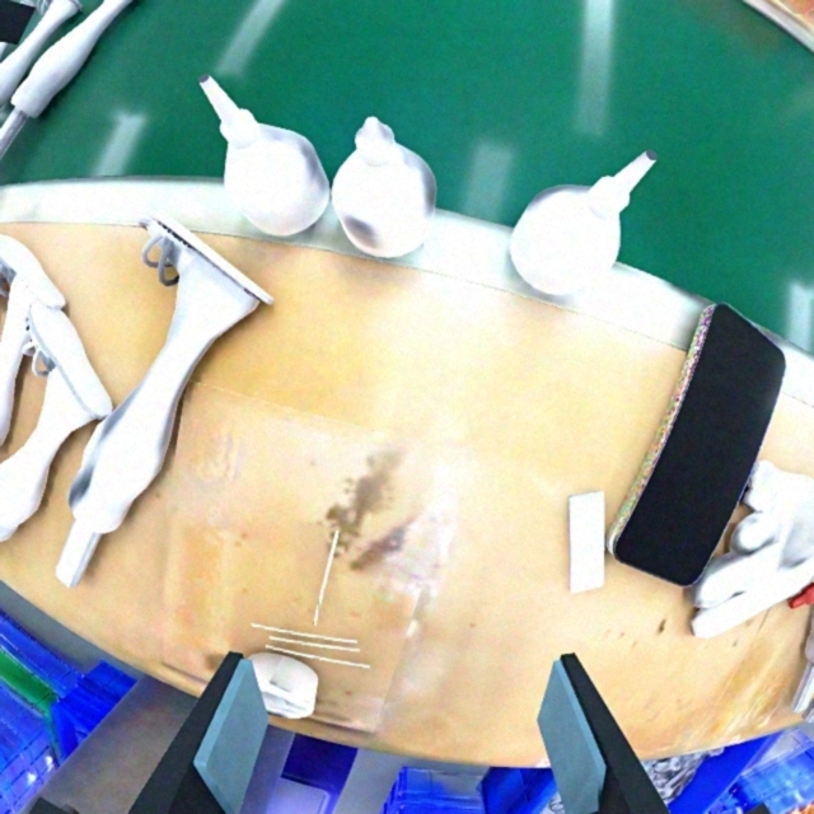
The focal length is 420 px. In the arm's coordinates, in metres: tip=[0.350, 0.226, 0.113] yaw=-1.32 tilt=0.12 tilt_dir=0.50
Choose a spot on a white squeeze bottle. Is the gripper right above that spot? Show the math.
White squeeze bottle: at (370, 196)
Where the gripper would land: (410, 554)
Error right in the image ≈ -0.013 m
Error up in the image ≈ 0.161 m
Image right, in the arm's axes = (cos(yaw), sin(yaw)) = (cos(-1.32), sin(-1.32)) = (0.248, -0.969)
Image up, in the arm's axes = (-sin(yaw), cos(yaw)) = (0.969, 0.248)
Move = error right × image right + error up × image up = -0.013 × (0.248, -0.969) + 0.161 × (0.969, 0.248) = (0.153, 0.053) m
Goal = tip + move = (0.350, 0.226) + (0.153, 0.053) = (0.503, 0.279) m
Distance to move = √(0.153² + 0.053²) = 0.162 m
Lined up (within 0.02 m)? 0.162 ≥ 0.02, so no
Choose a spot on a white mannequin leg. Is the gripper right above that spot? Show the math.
White mannequin leg: at (154, 402)
Where the gripper would land: (410, 554)
Error right in the image ≈ -0.126 m
Error up in the image ≈ 0.081 m
Image right, in the arm's axes = (cos(yaw), sin(yaw)) = (cos(-1.32), sin(-1.32)) = (0.248, -0.969)
Image up, in the arm's axes = (-sin(yaw), cos(yaw)) = (0.969, 0.248)
Move = error right × image right + error up × image up = -0.126 × (0.248, -0.969) + 0.081 × (0.969, 0.248) = (0.047, 0.142) m
Goal = tip + move = (0.350, 0.226) + (0.047, 0.142) = (0.397, 0.368) m
Distance to move = √(0.047² + 0.142²) = 0.150 m
Lined up (within 0.02 m)? 0.150 ≥ 0.02, so no
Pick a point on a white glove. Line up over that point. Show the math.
White glove: at (731, 599)
Where the gripper would land: (410, 554)
Error right in the image ≈ 0.207 m
Error up in the image ≈ -0.046 m
Image right, in the arm's axes = (cos(yaw), sin(yaw)) = (cos(-1.32), sin(-1.32)) = (0.248, -0.969)
Image up, in the arm's axes = (-sin(yaw), cos(yaw)) = (0.969, 0.248)
Move = error right × image right + error up × image up = 0.207 × (0.248, -0.969) + (-0.046) × (0.969, 0.248) = (0.007, -0.212) m
Goal = tip + move = (0.350, 0.226) + (0.007, -0.212) = (0.357, 0.014) m
Distance to move = √(0.007² + (-0.212)²) = 0.212 m
Already lined up (within 0.02 m)? 0.212 ≥ 0.02, so no
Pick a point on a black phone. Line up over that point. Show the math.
Black phone: at (707, 412)
Where the gripper would land: (410, 554)
Error right in the image ≈ 0.164 m
Error up in the image ≈ 0.075 m
Image right, in the arm's axes = (cos(yaw), sin(yaw)) = (cos(-1.32), sin(-1.32)) = (0.248, -0.969)
Image up, in the arm's axes = (-sin(yaw), cos(yaw)) = (0.969, 0.248)
Move = error right × image right + error up × image up = 0.164 × (0.248, -0.969) + 0.075 × (0.969, 0.248) = (0.113, -0.140) m
Goal = tip + move = (0.350, 0.226) + (0.113, -0.140) = (0.463, 0.086) m
Distance to move = √(0.113² + (-0.140)²) = 0.180 m
Already lined up (within 0.02 m)? 0.180 ≥ 0.02, so no
